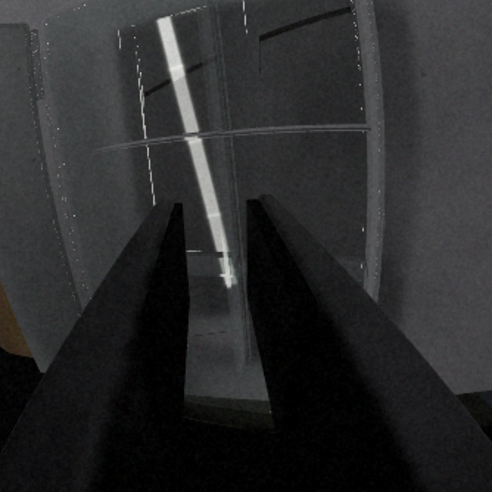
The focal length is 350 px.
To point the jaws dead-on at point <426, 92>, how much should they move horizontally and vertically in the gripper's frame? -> Right by 87 millimeters; up by 51 millimeters.
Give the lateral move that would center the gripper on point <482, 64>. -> Right by 111 millimeters.
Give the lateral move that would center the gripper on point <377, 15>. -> Right by 67 millimeters.
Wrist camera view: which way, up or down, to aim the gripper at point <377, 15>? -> Up.
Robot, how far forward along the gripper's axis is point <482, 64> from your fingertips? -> 35 millimeters.
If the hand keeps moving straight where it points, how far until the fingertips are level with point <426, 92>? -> 44 millimeters.
